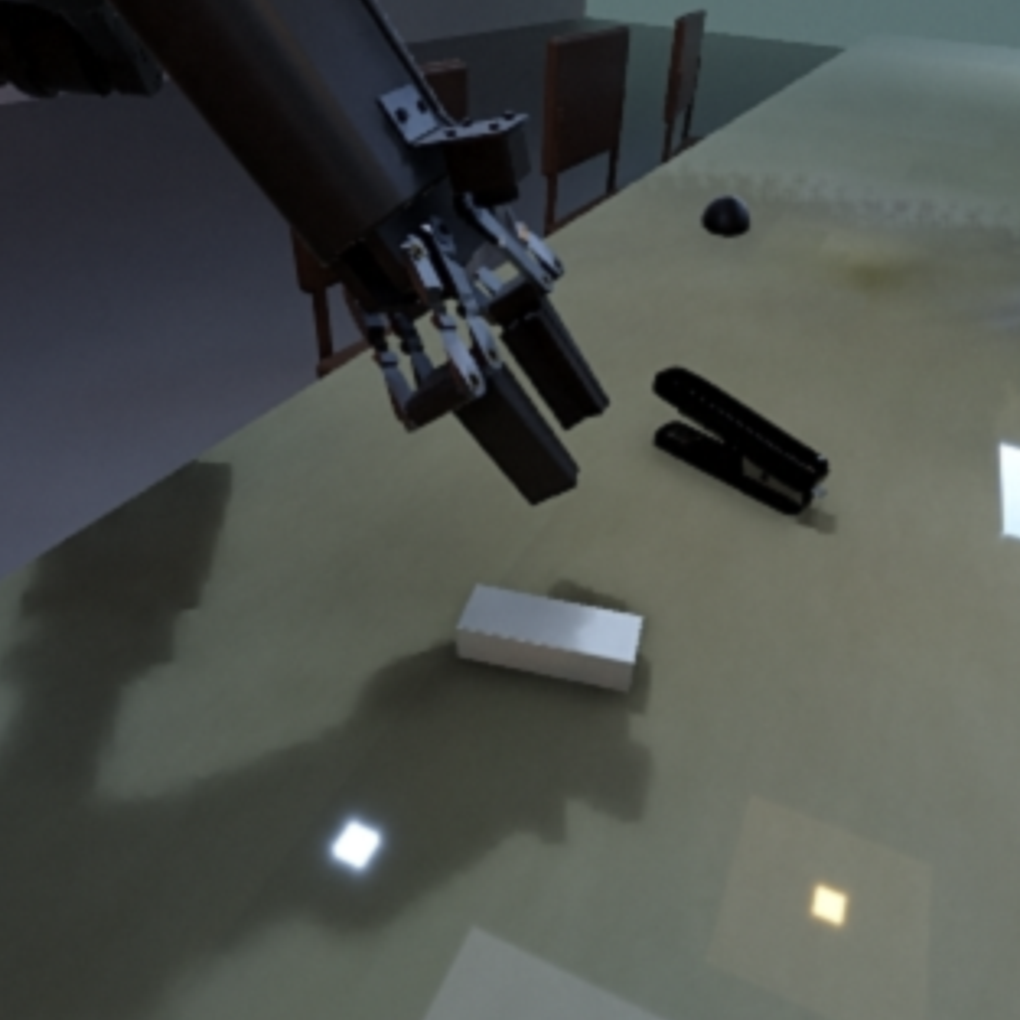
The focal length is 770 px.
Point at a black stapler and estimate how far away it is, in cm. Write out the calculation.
Pixel: (773, 457)
Edge pixels: (713, 478), (754, 410)
Size in pixels = √((754 − 713)² + (478 − 410)²) = 79 px
Actual size ≈ 4.8 cm
Distance from the camera = focal length × actual size ÷ size in pixels = 770 × 4.8 ÷ 79 = 46.8 cm
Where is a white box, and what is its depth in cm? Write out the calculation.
Pixel: (611, 650)
Edge pixels: (460, 619), (635, 654)
Size in pixels = √((635 − 460)² + (654 − 619)²) = 178 px
Actual size ≈ 7.9 cm
Distance from the camera = focal length × actual size ÷ size in pixels = 770 × 7.9 ÷ 178 = 34.2 cm
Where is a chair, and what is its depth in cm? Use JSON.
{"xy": [568, 96], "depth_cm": 169.6}
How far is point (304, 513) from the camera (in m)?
0.430
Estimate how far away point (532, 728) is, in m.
0.325
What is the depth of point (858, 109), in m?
1.629
